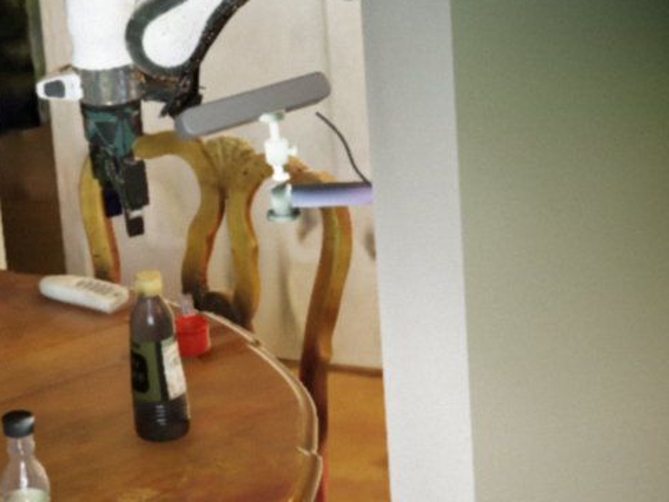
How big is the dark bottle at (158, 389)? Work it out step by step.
Real size ≈ 18.5 cm
Edges: (150, 296), (163, 442)
Apparent size = √((163 - 150)² + (442 - 296)²) = 147 px
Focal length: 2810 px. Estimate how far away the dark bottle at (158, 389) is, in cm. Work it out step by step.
Depth = focal length · real size / apparent size = 2810 · 18.5 / 147 = 353.6 cm
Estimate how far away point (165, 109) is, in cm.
324.4
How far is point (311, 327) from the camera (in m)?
3.806
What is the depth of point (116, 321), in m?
3.772
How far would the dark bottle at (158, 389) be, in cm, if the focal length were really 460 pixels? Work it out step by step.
Depth = focal length · real size / apparent size = 460 · 18.5 / 147 = 57.9 cm
